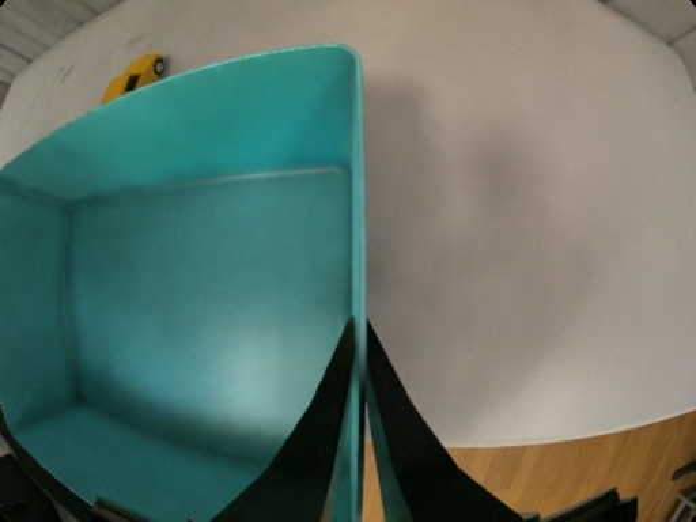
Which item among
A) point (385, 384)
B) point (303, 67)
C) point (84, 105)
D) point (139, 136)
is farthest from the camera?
point (84, 105)

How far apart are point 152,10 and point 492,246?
19.10 inches

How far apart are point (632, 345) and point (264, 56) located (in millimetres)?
323

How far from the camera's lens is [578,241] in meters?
0.174

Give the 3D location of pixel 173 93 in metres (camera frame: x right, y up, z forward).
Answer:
(-0.081, 0.078, 0.106)

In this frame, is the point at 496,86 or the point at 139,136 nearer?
the point at 139,136

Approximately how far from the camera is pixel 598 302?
17.0 centimetres

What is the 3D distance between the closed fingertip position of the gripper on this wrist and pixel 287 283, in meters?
0.094

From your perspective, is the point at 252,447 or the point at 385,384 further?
the point at 252,447

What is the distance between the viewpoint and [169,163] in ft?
0.575

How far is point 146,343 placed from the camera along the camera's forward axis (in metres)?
0.202

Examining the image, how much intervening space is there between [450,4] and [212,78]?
0.239m

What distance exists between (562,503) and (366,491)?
96.1 cm

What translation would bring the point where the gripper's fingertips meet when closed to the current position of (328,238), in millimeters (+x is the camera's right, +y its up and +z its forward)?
(-17, 38, 81)

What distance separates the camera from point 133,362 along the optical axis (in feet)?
0.667

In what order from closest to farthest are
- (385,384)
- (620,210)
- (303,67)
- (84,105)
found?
1. (385,384)
2. (303,67)
3. (620,210)
4. (84,105)

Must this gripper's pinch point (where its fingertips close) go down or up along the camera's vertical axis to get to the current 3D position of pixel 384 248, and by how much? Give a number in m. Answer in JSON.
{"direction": "up", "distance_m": 0.032}

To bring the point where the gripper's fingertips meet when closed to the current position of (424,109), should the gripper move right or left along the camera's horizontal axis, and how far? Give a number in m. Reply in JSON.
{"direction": "right", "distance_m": 0.051}

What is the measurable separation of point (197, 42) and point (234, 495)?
1.294 ft

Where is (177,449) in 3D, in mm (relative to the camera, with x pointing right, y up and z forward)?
(-144, -159, 186)

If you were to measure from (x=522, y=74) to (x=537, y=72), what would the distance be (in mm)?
18

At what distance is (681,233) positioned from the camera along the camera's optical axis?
158 mm

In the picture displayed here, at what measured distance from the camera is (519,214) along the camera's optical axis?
0.180 meters

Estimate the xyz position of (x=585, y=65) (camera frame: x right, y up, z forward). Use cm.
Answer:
(22.8, 18.8, 17.5)

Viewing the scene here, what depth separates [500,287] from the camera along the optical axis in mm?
180

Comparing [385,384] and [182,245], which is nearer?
[385,384]

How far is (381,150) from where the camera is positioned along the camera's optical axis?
0.192 metres
